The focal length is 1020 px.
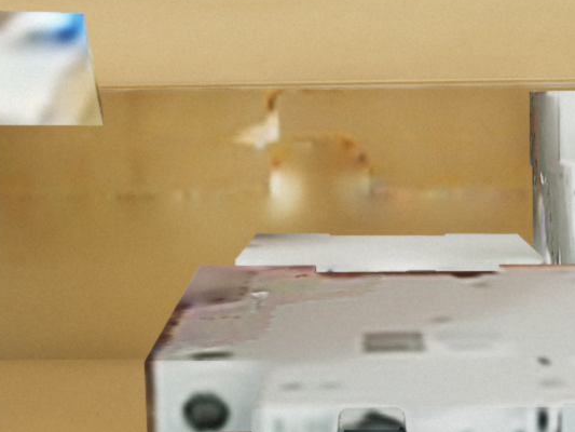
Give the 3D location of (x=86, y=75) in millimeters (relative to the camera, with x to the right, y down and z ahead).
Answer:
(-30, -21, 158)

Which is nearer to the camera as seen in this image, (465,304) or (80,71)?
(80,71)

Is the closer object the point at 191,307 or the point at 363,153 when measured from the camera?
the point at 191,307

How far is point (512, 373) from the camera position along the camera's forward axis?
163 mm

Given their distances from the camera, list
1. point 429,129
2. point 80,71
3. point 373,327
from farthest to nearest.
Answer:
point 429,129 > point 373,327 > point 80,71

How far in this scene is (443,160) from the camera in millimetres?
351

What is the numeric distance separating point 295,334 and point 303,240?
6.19 inches

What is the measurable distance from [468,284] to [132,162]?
17.9cm

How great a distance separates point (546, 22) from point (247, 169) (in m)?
0.18

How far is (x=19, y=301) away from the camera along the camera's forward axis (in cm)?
36.8

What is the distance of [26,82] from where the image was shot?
0.519 ft

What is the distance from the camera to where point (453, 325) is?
0.18 meters

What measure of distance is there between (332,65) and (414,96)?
119 mm

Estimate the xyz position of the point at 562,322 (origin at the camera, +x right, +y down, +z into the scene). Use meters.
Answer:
(0.050, 0.020, 0.185)

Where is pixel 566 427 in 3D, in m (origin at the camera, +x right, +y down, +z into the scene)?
(0.042, 0.032, 0.152)

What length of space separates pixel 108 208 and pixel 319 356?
7.95 inches

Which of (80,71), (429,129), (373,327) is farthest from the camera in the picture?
(429,129)

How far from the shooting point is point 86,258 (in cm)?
36.4

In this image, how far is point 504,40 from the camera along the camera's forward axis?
0.687 ft

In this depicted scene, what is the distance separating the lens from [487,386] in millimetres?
159

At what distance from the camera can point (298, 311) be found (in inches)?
7.70

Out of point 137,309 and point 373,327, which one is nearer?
point 373,327

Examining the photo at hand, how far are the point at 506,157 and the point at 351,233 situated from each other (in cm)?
6.0
